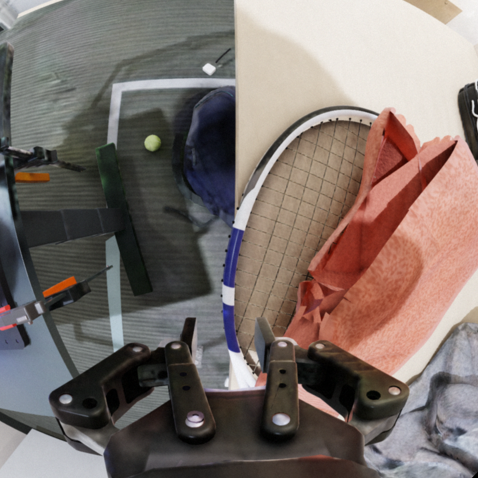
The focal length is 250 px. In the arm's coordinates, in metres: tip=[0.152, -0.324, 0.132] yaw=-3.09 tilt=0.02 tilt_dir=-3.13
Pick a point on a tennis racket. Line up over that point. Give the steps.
Tennis racket: pixel (249, 379)
Where the gripper would land: (221, 296)
Error right in the picture ≈ 0.029 m
Error up in the picture ≈ -0.092 m
Picture right, in the arm's axes = (cos(yaw), sin(yaw)) = (cos(-3.09), sin(-3.09)) = (-0.999, -0.052)
Picture up, in the arm's axes = (-sin(yaw), cos(yaw)) = (0.052, -0.999)
Move = error right × picture right + error up × picture up = 0.029 × (-0.999, -0.052) + (-0.092) × (0.052, -0.999) = (-0.034, 0.090) m
Goal = tip + move = (0.152, -0.324) + (-0.034, 0.090) = (0.118, -0.234) m
Distance to move = √((-0.034)² + 0.090²) = 0.096 m
Lined up to begin with (within 0.02 m)? 0.096 ≥ 0.02, so no
